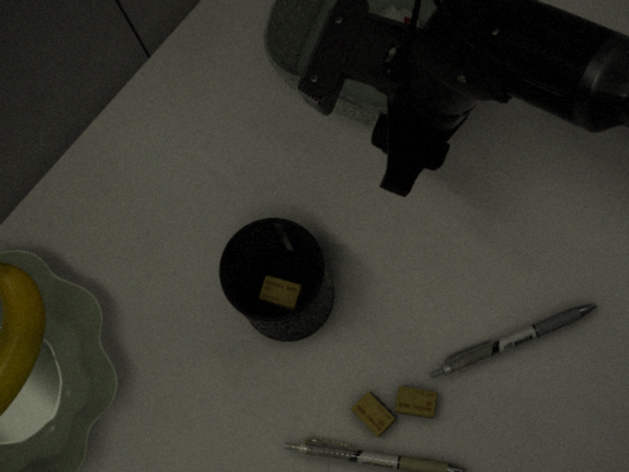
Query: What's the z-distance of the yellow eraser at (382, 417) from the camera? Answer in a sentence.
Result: Looking through the camera, the yellow eraser at (382, 417) is about 1.017 meters away.
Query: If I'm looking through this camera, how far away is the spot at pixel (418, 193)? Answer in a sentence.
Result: Seen from the camera, the spot at pixel (418, 193) lies at a depth of 1.075 meters.
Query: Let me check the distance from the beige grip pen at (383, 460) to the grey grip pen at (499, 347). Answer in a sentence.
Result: From the beige grip pen at (383, 460) to the grey grip pen at (499, 347) it is 0.133 meters.
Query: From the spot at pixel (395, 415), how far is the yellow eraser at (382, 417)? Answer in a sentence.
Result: The vector from the spot at pixel (395, 415) to the yellow eraser at (382, 417) has a length of 0.017 meters.
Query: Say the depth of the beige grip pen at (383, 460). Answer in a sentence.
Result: The depth at the beige grip pen at (383, 460) is 1.009 meters.
